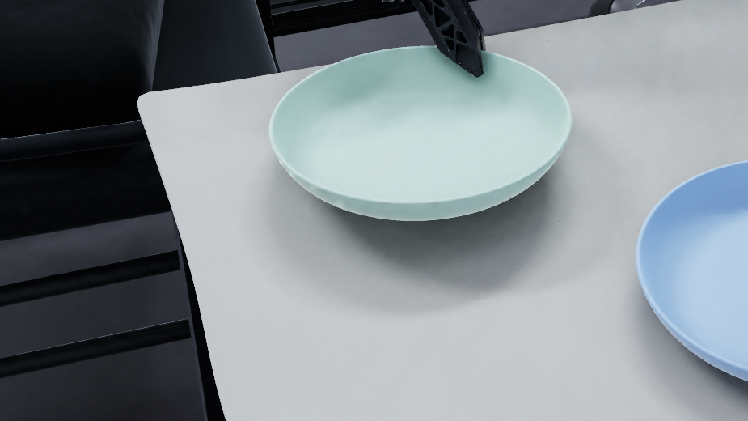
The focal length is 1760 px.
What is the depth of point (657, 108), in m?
1.189
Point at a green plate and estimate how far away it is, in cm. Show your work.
Location: (381, 108)
Endpoints: (268, 133), (570, 133)
Apparent span = 570 - 268 = 302 px
Real span ~ 19.3 cm
Depth = focal length * real span / apparent span = 1760 * 19.3 / 302 = 112.5 cm
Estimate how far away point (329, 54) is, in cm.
259.4
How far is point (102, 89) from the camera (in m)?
1.638
